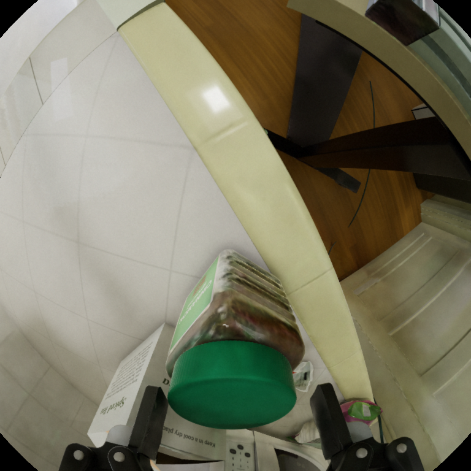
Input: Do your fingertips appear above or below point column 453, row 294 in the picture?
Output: below
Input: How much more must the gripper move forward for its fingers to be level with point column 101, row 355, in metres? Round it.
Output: 0.10 m
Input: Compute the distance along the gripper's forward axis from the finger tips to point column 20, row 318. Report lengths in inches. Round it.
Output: 4 in
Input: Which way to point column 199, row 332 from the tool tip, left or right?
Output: left
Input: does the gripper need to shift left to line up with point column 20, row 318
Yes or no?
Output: yes
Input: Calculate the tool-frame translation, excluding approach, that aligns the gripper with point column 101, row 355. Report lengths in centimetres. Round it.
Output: left 20 cm and down 14 cm
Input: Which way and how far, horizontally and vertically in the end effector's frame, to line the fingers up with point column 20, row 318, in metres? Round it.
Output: left 0.41 m and down 0.12 m
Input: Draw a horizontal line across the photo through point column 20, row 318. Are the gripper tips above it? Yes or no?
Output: no
